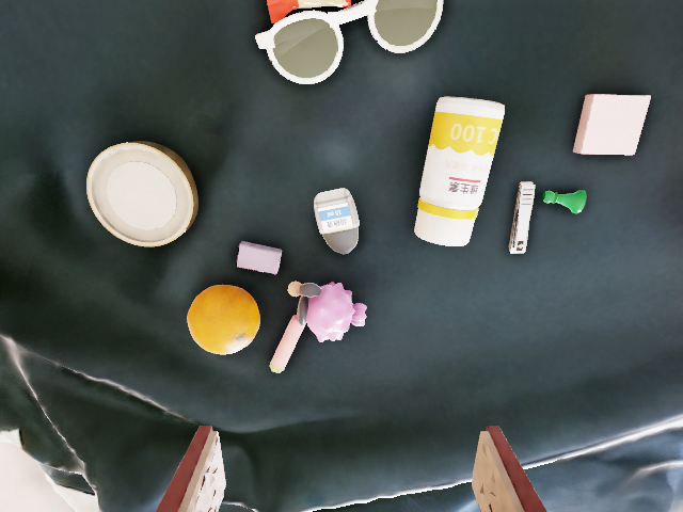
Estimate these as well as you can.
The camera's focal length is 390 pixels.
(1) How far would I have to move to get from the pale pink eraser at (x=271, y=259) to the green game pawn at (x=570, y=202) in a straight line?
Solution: 22.2 cm
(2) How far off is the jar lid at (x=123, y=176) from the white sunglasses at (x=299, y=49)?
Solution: 14.6 cm
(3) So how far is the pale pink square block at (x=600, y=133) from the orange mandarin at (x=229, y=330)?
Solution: 29.0 cm
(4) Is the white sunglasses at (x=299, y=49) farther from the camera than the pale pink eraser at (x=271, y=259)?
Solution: No
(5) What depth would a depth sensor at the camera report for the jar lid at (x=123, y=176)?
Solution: 26.6 cm
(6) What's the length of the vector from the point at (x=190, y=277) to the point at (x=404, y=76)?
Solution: 21.7 cm
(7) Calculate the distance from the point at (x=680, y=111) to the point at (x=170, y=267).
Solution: 38.8 cm
